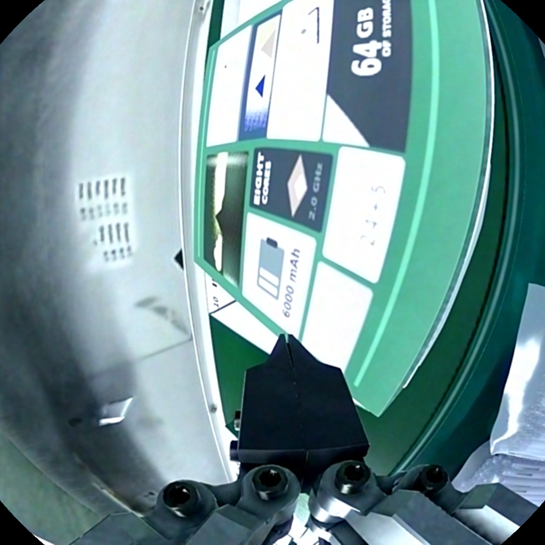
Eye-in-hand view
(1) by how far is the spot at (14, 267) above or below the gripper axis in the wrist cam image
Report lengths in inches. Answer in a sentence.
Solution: For the arm to point straight at the spot at (14, 267), its up/down shift in the gripper's own frame is 0.2 inches up.
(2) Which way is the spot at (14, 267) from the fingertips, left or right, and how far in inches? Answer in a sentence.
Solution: To be in line with the spot at (14, 267), the fingertips should slide 14.7 inches to the left.
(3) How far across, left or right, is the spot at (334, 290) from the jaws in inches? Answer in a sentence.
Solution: Lining my fingers up with the spot at (334, 290) takes a sideways move of 1.1 inches to the right.
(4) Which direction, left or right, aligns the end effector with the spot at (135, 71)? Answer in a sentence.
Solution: In this image, the spot at (135, 71) sits on the gripper's left.
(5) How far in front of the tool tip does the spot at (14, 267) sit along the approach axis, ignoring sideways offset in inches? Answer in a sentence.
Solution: Counting only the direction the gripper points, the spot at (14, 267) is ahead of the jaw tips by 4.6 inches.
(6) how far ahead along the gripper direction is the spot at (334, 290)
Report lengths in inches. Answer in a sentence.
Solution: The remaining forward travel before the fingers are even with the spot at (334, 290) is 1.4 inches.
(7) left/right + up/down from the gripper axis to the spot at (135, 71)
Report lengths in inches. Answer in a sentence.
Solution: In the gripper's frame, pointing the fingers straight at the spot at (135, 71) calls for a shift of 8.7 inches to the left and 11.6 inches up.
